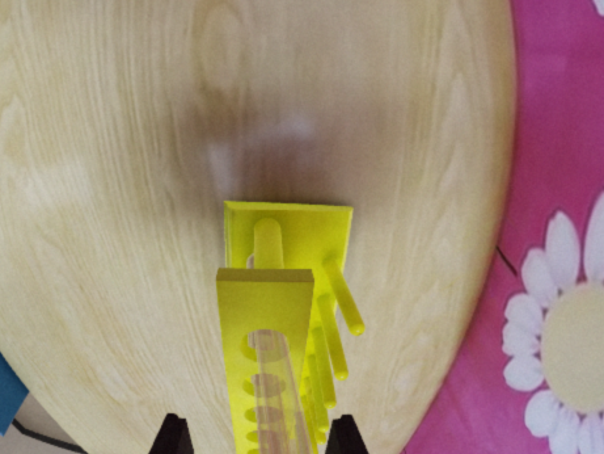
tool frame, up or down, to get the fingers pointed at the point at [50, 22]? It's up.
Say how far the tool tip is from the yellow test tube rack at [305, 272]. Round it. My estimate: 3 inches.
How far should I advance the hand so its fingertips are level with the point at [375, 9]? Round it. Roughly 4 inches.
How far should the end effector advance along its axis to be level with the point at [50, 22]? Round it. About 3 inches, forward only.
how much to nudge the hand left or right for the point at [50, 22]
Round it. 6 inches left.
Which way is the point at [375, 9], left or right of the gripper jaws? Easy: right.
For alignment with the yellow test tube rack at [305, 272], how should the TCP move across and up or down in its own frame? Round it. Go 1 inch right and 2 inches up.
